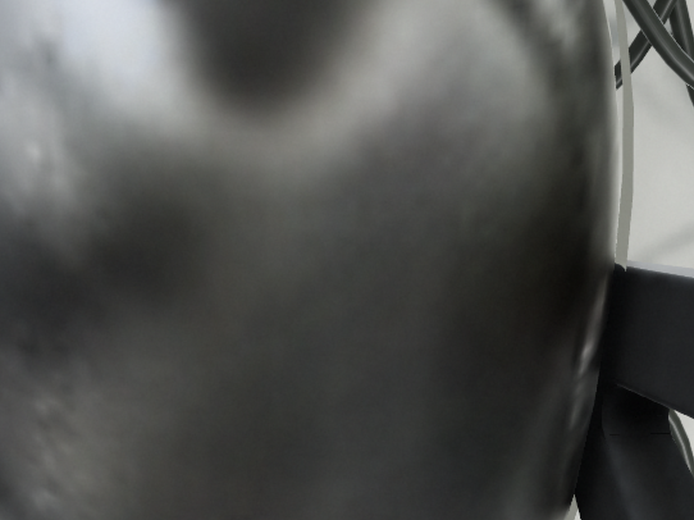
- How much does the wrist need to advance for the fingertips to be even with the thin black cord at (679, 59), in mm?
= 44
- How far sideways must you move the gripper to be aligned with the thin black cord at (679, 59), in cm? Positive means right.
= 5.4
